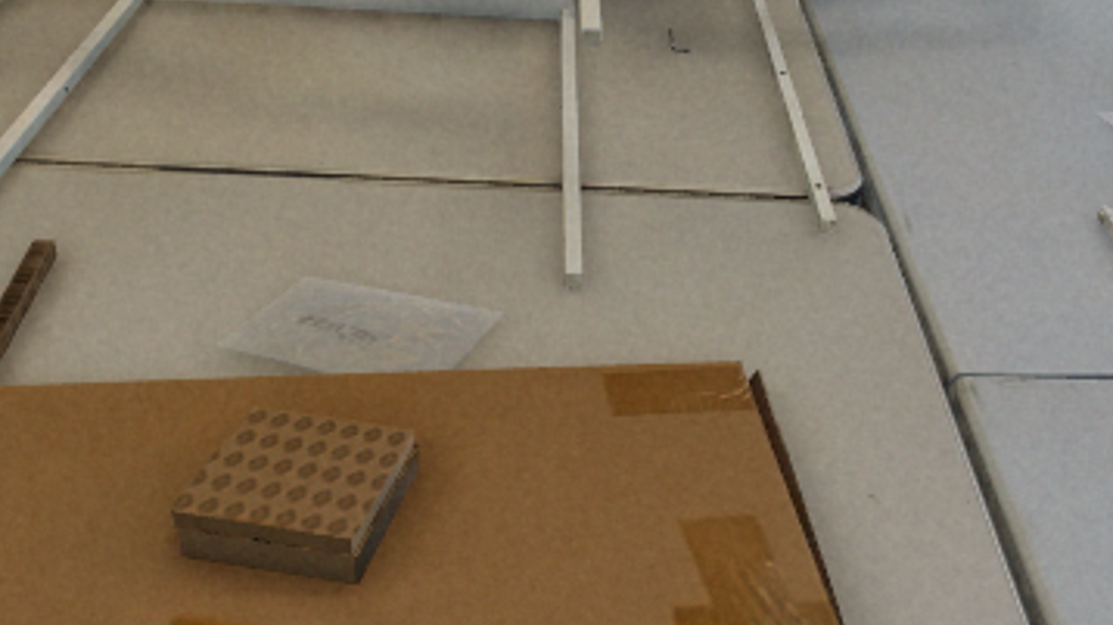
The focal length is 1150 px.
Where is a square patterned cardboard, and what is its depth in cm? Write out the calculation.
Position in the image: (340, 464)
Edges: (205, 465), (387, 493)
Size in pixels = sqrt((387 - 205)^2 + (493 - 465)^2) = 184 px
True size: about 10.8 cm
Depth = focal length * true size / size in pixels = 1150 * 10.8 / 184 = 67.5 cm
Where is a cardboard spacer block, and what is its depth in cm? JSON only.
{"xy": [197, 542], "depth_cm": 64.6}
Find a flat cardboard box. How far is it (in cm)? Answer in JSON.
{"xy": [682, 620], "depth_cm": 64.6}
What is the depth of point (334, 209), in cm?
105.4
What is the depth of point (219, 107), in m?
1.181
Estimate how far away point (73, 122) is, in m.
1.126
